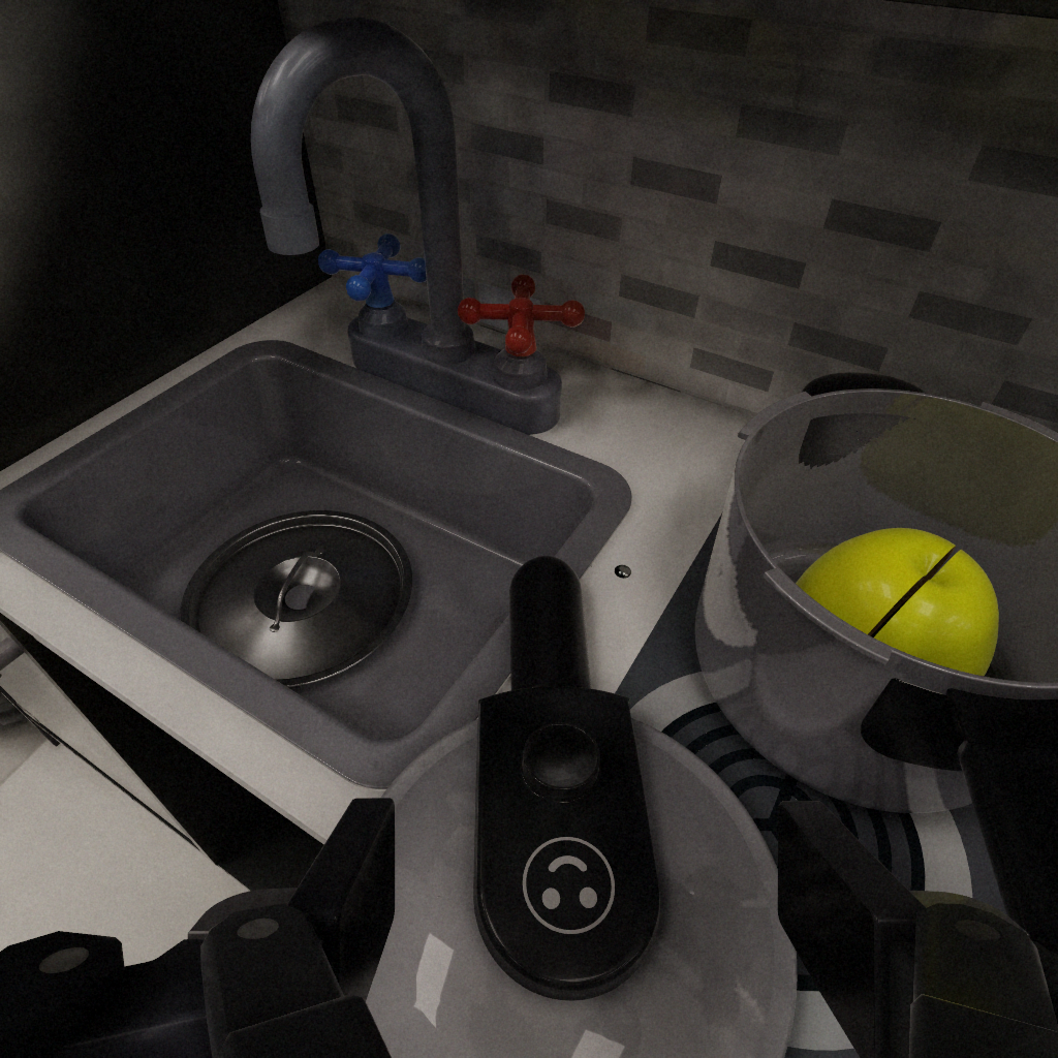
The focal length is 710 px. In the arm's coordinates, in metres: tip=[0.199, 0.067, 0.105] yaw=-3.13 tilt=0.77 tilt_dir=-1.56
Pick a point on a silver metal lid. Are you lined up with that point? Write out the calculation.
Silver metal lid: pixel (308, 638)
Where the gripper would land if lowered straight down: (567, 944)
Offset right in the picture ≈ -0.120 m
Offset up in the picture ≈ 0.158 m
Picture right, in the arm's axes = (cos(yaw), sin(yaw)) = (cos(-3.13), sin(-3.13)) = (-1.000, -0.012)
Picture up, in the arm's axes = (-sin(yaw), cos(yaw)) = (0.012, -1.000)
Move = offset right × picture right + offset up × picture up = -0.120 × (-1.000, -0.012) + 0.158 × (0.012, -1.000) = (0.122, -0.157) m
New position = tip + move = (0.199, 0.067) + (0.122, -0.157) = (0.321, -0.090) m
Distance to move = √(0.122² + (-0.157)²) = 0.199 m
Lined up (within 0.02 m)? 0.199 ≥ 0.02, so no
